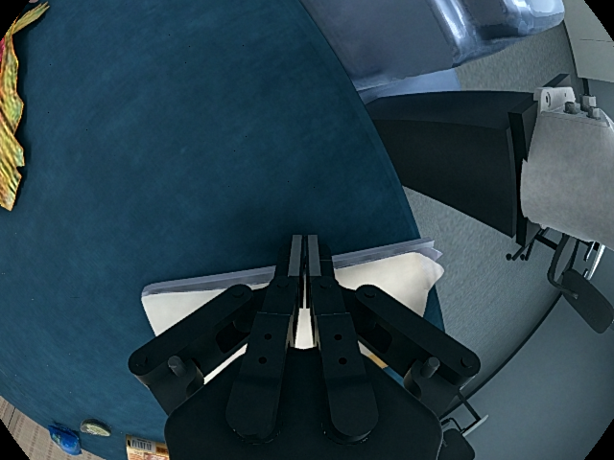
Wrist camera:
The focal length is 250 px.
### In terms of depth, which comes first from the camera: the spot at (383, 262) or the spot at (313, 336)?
the spot at (313, 336)

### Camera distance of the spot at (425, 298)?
18.9 cm

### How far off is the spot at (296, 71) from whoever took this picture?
11.0 cm

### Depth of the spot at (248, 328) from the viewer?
10.0 cm

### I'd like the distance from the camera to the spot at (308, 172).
13.4 cm

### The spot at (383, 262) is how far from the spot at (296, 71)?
12.6 cm

